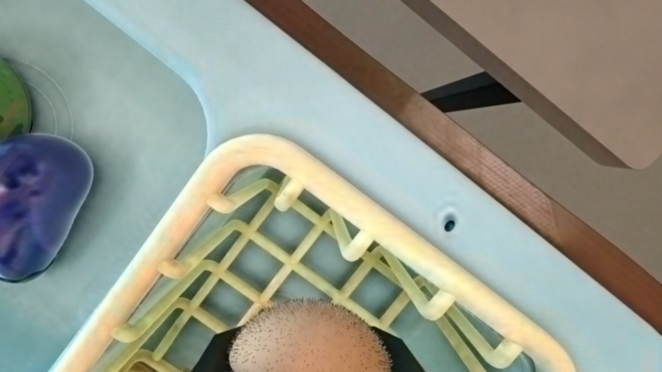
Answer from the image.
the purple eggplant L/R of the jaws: left
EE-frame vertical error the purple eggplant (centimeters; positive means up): 5.4
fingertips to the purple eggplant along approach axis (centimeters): 1.6
